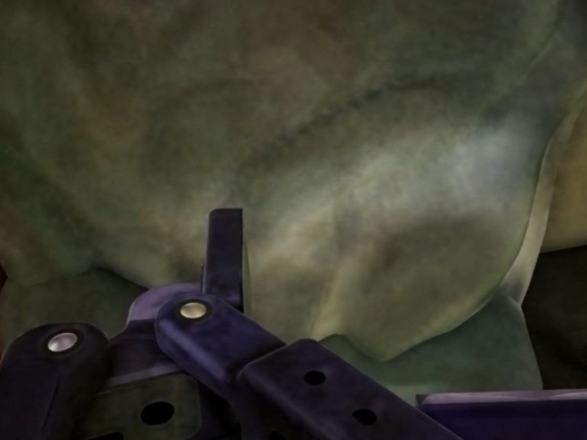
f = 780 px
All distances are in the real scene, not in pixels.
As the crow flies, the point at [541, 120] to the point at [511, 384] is ten centimetres.
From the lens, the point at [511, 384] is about twenty-seven centimetres away.
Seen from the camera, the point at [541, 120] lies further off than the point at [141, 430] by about twelve centimetres.
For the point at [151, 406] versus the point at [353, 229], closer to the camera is the point at [151, 406].
